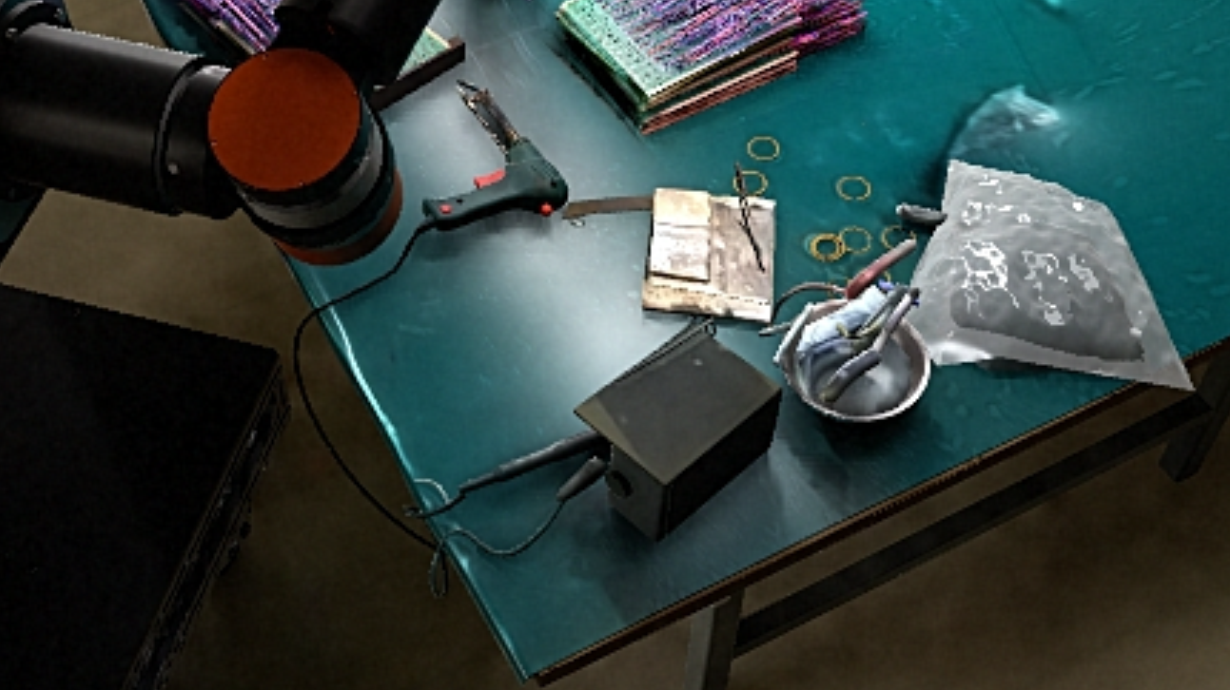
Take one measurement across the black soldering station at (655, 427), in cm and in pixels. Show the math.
True size ~ 13.5 cm
Edges: (614, 379), (713, 495)
Size in pixels = sqrt((713 - 614)**2 + (495 - 379)**2) = 153 px
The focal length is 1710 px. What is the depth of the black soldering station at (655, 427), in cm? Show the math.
Distance = focal length * true size / size in pixels = 1710 * 13.5 / 153 = 150.9 cm
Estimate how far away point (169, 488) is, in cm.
189.6
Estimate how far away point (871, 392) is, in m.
1.500
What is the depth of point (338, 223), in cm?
134.2
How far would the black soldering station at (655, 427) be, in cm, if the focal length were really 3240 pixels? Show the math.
Distance = focal length * true size / size in pixels = 3240 * 13.5 / 153 = 285.9 cm
